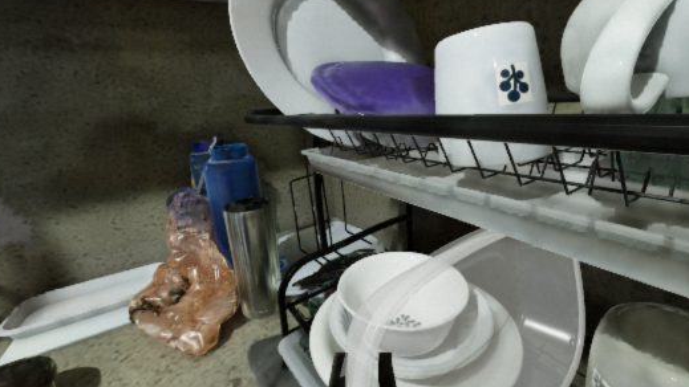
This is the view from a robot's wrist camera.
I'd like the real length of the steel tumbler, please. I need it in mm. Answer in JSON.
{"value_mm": 199}

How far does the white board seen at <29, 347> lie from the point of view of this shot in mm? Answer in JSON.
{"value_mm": 476}

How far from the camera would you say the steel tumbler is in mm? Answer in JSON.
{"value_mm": 501}

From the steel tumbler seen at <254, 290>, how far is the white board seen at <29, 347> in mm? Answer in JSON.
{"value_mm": 341}

